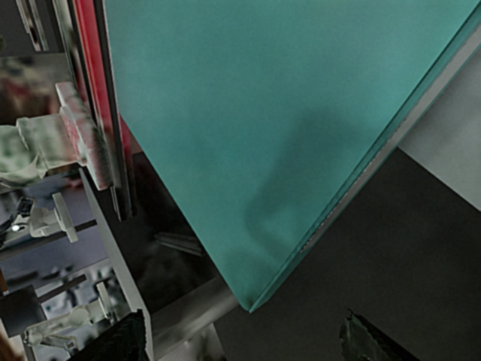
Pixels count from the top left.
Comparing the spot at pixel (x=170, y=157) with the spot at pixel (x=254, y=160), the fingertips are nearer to the spot at pixel (x=254, y=160).
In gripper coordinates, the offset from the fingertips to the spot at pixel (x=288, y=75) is 1.5cm right, 9.6cm up and 1.0cm forward.
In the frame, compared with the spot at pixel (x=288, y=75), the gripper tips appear lower.
